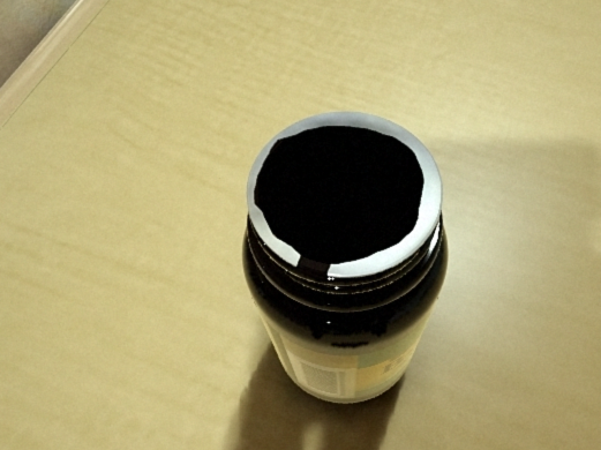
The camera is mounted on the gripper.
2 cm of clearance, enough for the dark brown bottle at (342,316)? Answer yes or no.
no
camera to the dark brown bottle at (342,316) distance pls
9.9 cm
